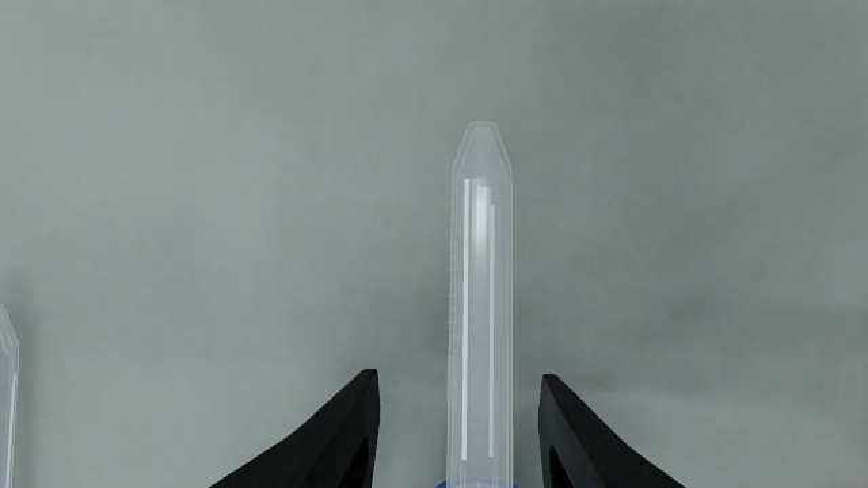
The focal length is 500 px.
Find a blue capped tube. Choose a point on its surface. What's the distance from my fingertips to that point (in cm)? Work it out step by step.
Where the fingertips would meet: pixel (458, 392), depth: about 11.5 cm
Blue capped tube: pixel (478, 370), depth: about 11.6 cm
Ahead = object depth - fingertip depth = 11.6 - 11.5 = 0.1 cm
Right of the fingertips: about 0.4 cm
Down from the fingertips: about -0.5 cm
Total distance = sqrt(ahead^2 + right^2 + down^2) = sqrt(0.1^2 + 0.4^2 + (-0.5)^2) = 0.6 cm
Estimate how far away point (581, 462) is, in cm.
7.8
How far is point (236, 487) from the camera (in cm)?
6.5
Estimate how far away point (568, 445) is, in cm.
8.5
